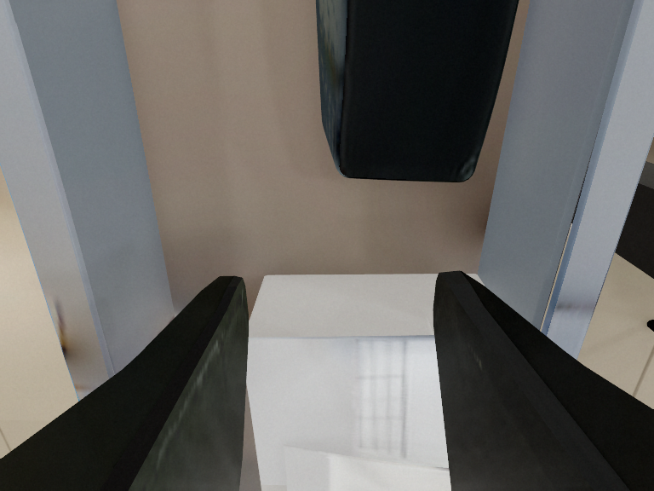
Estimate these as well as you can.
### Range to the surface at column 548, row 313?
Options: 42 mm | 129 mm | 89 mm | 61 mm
89 mm

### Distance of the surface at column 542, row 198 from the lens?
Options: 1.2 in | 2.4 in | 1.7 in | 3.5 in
3.5 in

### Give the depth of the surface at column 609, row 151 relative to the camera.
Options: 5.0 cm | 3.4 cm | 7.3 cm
7.3 cm

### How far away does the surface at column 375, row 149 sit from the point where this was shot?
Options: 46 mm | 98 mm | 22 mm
98 mm

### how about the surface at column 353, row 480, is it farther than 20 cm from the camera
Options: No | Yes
No

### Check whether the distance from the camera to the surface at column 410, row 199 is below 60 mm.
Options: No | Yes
No

